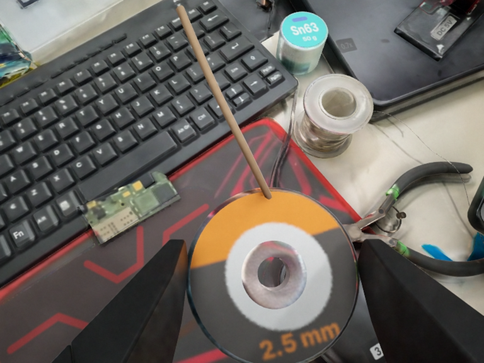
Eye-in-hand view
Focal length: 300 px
[request] how much left or right till im lined up with the solder wire spool
In centimetres, please.
[reply] right by 6.6 centimetres
[request] How far is the small cylindrical container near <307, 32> from the end effector fingertips in centimetres?
[reply] roughly 21.9 centimetres
[request] how far do my fingers have to go to hit the black green pliers, each way
In centimetres, please.
[reply] right by 13.4 centimetres, then down by 9.5 centimetres, then forward by 8.4 centimetres
[request] How far must the arm move sideways so the gripper is aligned with the small green circuit board near <140, 207> in centimetres?
[reply] left by 8.2 centimetres
[request] How far does the hand have to reach forward to get level with the small green circuit board near <140, 207> in centimetres?
[reply] roughly 11.7 centimetres
